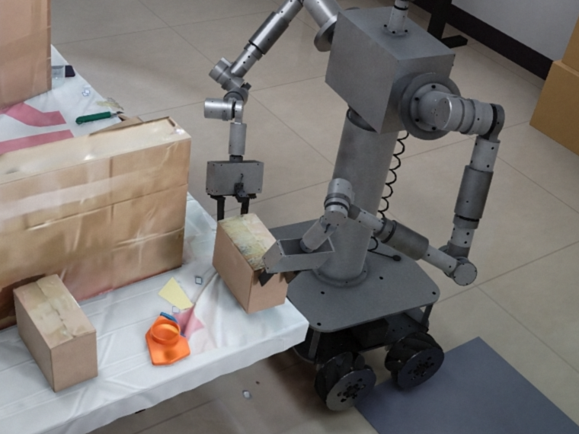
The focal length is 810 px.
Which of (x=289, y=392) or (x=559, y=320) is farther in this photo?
(x=559, y=320)

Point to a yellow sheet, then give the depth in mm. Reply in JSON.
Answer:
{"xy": [171, 287], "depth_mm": 2137}

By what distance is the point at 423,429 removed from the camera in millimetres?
2524

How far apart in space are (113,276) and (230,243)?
31.3cm

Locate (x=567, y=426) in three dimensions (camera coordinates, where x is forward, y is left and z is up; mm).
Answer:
(2630, -888, -668)

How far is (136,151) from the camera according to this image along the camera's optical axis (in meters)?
1.874

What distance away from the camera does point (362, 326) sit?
2.529m

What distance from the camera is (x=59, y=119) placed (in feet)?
8.898

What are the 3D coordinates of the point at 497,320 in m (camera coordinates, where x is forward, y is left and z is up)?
(2.985, -0.754, -0.378)

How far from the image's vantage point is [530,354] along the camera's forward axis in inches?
113.06

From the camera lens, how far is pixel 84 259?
6.461 ft

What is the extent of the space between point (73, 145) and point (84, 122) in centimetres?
90.5

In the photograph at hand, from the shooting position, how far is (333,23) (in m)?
2.261

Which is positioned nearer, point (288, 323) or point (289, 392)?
point (288, 323)

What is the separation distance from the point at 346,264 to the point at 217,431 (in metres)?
0.636

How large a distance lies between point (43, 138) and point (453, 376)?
156.4cm

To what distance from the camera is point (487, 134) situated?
6.131 ft

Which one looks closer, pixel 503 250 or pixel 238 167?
pixel 238 167
